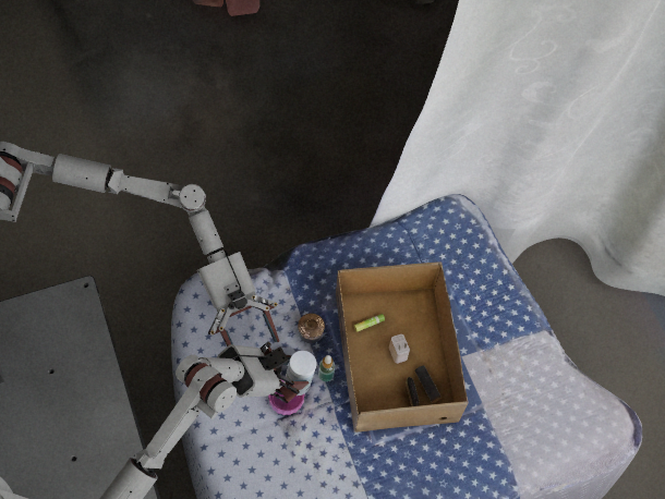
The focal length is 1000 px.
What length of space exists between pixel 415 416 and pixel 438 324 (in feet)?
0.757

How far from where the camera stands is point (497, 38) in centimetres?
157.1

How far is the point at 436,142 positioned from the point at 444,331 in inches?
15.42

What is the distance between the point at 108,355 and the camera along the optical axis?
6.603ft

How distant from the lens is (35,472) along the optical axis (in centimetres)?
189.4

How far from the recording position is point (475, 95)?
5.671 ft

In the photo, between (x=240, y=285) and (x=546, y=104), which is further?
(x=240, y=285)

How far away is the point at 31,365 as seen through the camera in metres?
1.994

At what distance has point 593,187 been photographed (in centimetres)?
230.6

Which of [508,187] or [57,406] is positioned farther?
[508,187]

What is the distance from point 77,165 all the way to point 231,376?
1.688ft

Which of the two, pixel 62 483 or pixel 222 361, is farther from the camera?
pixel 62 483

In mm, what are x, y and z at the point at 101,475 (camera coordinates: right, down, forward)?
(-436, 428, 1898)

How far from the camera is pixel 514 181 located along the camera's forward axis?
207.7 centimetres

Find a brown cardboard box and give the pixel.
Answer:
(422, 299)

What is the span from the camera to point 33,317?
2.043 metres

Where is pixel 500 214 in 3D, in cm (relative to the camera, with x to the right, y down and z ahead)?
(37.4, -7.9, 222.0)

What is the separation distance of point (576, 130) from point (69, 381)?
3.604ft
